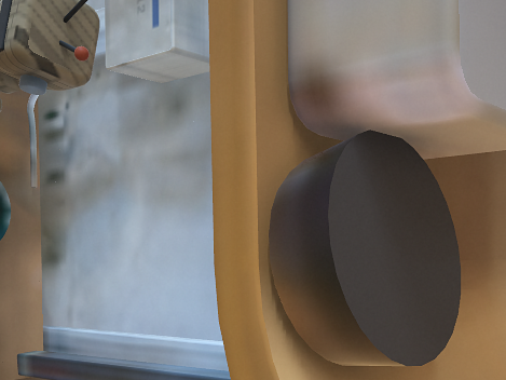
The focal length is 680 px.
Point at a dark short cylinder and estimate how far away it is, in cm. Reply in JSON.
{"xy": [359, 220], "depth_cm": 15.7}
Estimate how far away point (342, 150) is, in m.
0.157
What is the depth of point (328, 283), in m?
0.150
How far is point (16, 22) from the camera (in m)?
0.423
